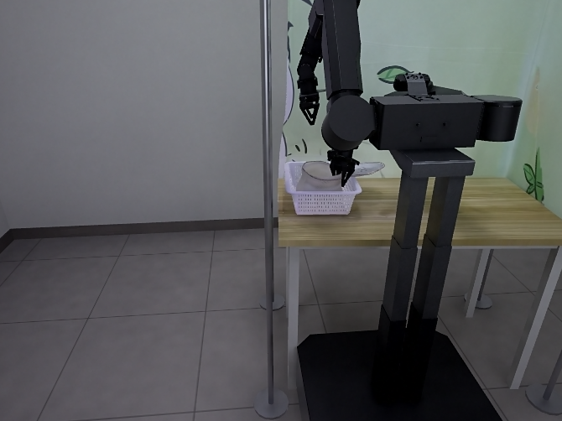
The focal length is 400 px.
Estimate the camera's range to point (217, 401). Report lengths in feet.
5.3 ft
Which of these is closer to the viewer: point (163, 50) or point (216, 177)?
point (163, 50)
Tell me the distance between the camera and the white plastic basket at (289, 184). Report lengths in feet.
4.9 ft
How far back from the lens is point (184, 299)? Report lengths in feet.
7.2 ft
